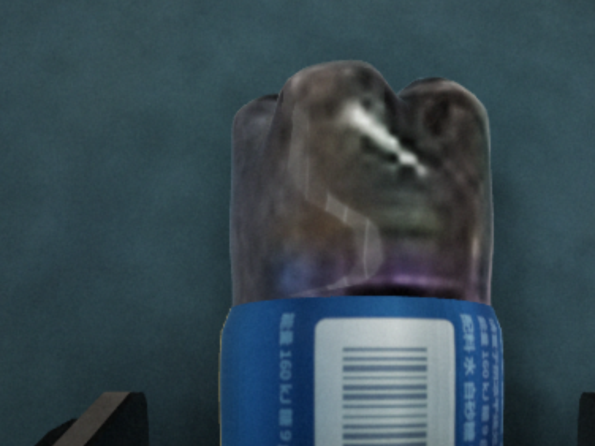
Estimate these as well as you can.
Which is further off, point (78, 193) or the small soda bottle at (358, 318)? point (78, 193)
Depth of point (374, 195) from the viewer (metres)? 0.109
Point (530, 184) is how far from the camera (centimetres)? 16.6
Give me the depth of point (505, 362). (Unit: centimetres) 15.5
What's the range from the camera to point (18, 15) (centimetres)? 19.7
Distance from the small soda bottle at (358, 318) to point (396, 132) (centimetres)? 3.5
